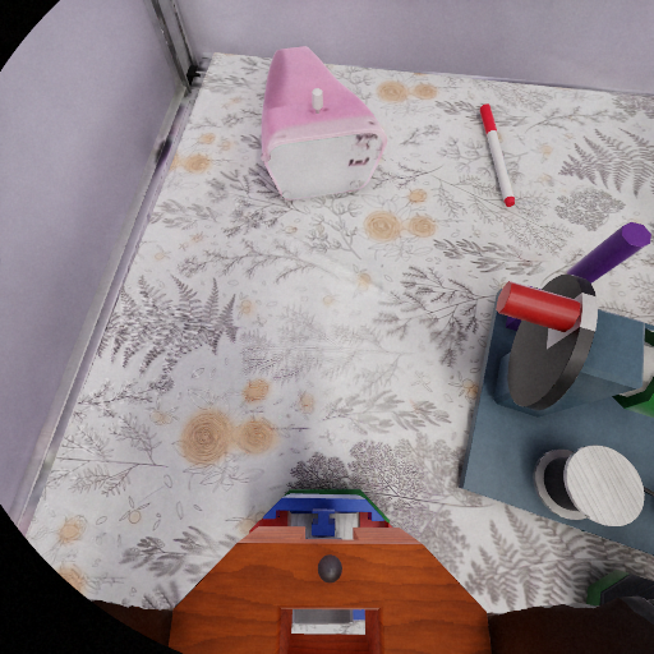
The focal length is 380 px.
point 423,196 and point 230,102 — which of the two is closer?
point 423,196

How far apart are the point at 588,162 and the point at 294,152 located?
33.5 centimetres

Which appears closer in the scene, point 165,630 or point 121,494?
point 165,630

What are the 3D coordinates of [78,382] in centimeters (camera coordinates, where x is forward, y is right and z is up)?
(34.9, -22.8, -5.1)

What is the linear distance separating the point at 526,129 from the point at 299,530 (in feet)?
1.656

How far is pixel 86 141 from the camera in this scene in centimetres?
38.1

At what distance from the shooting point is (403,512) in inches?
11.74

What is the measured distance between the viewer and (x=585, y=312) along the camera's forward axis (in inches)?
8.00

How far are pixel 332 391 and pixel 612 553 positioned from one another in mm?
245

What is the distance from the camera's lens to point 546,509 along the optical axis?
289 mm

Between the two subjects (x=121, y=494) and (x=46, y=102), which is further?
(x=46, y=102)

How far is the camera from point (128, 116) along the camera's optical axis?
1.450 feet

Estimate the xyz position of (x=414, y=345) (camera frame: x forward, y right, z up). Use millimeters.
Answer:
(349, 80, -17)

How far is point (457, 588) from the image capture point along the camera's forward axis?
0.094 metres

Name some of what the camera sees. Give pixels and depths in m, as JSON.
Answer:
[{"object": "pink wedge-shaped box", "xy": [307, 105], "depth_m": 0.355}]

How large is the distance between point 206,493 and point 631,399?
11.98 inches

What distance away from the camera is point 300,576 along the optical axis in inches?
3.72

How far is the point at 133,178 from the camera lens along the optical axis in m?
0.466
